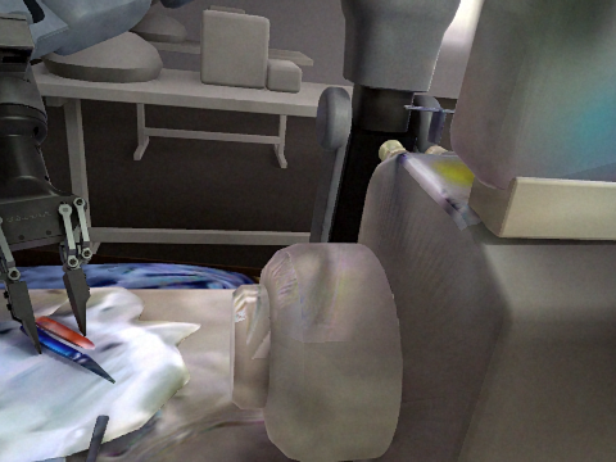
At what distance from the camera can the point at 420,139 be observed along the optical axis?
109.5 centimetres

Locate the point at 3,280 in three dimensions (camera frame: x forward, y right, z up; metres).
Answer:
(0.393, -0.242, -0.039)

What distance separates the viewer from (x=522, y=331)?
0.564 feet

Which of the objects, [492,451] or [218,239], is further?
[218,239]

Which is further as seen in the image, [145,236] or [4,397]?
[145,236]

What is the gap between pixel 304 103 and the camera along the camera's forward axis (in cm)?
167.0

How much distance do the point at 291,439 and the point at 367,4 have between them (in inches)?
34.25

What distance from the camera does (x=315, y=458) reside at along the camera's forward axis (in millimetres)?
268

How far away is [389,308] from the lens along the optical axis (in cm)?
26.2

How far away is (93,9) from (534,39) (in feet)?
1.62

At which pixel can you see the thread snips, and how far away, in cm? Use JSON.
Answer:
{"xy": [53, 327], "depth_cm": 41.9}

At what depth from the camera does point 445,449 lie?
8.13 inches

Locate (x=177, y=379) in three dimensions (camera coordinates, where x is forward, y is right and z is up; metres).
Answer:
(0.363, -0.096, -0.110)

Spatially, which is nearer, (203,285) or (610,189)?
(610,189)

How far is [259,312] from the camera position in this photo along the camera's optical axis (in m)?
0.28

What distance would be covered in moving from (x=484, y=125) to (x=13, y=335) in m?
0.41

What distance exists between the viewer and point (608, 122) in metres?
0.17
